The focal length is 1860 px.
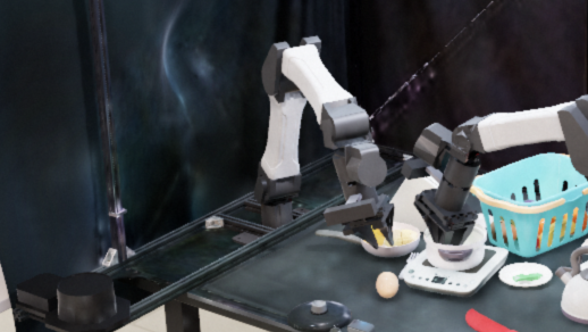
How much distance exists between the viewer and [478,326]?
330.0cm

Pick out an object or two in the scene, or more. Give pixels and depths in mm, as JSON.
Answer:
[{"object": "square toy induction cooker", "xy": [444, 280], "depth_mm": 3429}, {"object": "teal basket", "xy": [527, 223], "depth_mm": 3513}, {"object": "white pot", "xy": [439, 257], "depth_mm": 3438}]

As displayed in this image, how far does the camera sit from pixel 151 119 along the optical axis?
11.864 ft

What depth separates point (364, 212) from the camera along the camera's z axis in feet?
10.692

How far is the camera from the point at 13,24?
336.9 cm

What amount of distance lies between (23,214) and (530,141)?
96.8cm

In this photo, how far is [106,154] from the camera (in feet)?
11.584

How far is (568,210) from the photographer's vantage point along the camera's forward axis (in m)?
3.562

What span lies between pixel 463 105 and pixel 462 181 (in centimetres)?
57.0

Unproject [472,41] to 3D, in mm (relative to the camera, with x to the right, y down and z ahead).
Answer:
(371, -258, 3859)

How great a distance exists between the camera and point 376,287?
3437mm

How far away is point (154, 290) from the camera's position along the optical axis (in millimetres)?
3568

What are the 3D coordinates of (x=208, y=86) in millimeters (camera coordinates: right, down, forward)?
(-176, -162, 3833)

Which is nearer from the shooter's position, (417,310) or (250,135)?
(417,310)

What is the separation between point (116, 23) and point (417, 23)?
0.747m

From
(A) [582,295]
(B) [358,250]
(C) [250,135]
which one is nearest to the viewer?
(A) [582,295]

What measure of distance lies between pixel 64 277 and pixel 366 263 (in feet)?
1.930

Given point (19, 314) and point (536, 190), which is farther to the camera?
point (536, 190)
